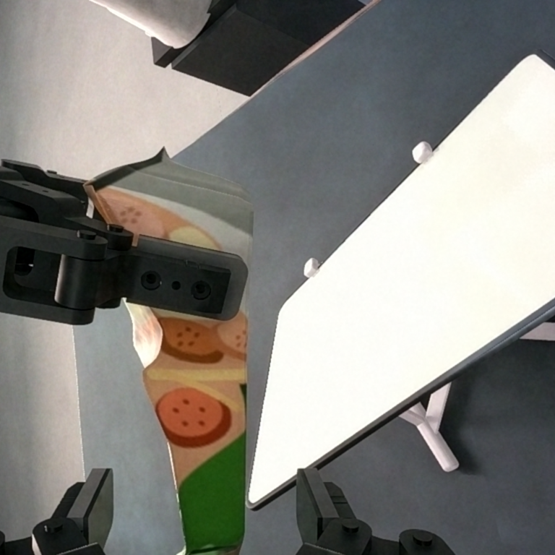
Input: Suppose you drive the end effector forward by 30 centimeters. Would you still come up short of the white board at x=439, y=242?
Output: No
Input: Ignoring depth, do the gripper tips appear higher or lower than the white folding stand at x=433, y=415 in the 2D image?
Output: Lower
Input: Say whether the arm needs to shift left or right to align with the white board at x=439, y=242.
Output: right
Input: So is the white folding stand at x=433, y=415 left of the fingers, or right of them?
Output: right
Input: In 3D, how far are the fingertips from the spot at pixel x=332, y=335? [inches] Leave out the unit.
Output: 8.3
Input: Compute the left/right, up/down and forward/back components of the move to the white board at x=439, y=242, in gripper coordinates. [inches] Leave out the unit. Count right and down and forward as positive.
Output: (5.6, -3.6, 5.3)
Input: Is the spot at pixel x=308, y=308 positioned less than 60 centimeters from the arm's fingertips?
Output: Yes
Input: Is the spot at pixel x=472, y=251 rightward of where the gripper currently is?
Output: Yes
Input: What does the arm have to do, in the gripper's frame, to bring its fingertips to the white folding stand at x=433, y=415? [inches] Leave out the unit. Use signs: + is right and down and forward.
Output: (7.1, 1.9, 8.7)
